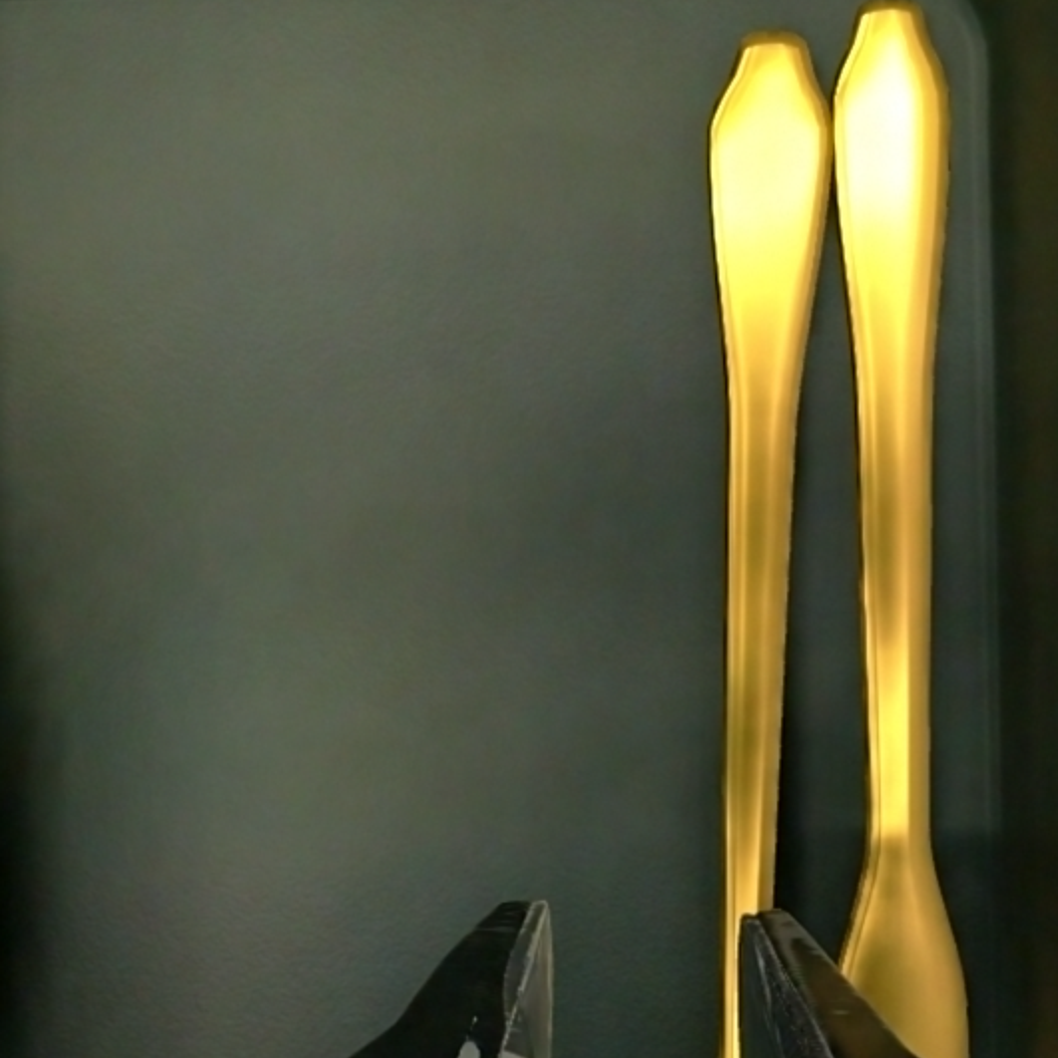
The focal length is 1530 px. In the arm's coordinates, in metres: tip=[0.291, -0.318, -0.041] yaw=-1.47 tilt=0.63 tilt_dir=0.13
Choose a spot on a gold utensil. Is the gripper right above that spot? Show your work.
Gold utensil: pixel (768, 106)
Going straight down, the gripper lands at: (653, 759)
Error right in the image ≈ 0.014 m
Error up in the image ≈ 0.075 m
Image right, in the arm's axes = (cos(yaw), sin(yaw)) = (cos(-1.47), sin(-1.47)) = (0.101, -0.995)
Image up, in the arm's axes = (-sin(yaw), cos(yaw)) = (0.995, 0.101)
Move = error right · image right + error up · image up = 0.014 · (0.101, -0.995) + 0.075 · (0.995, 0.101) = (0.076, -0.006) m
New position = tip + move = (0.291, -0.318) + (0.076, -0.006) = (0.367, -0.324) m
Length of the move = √(0.076² + (-0.006)²) = 0.076 m
Lined up (within 0.02 m)? 0.076 ≥ 0.02, so no
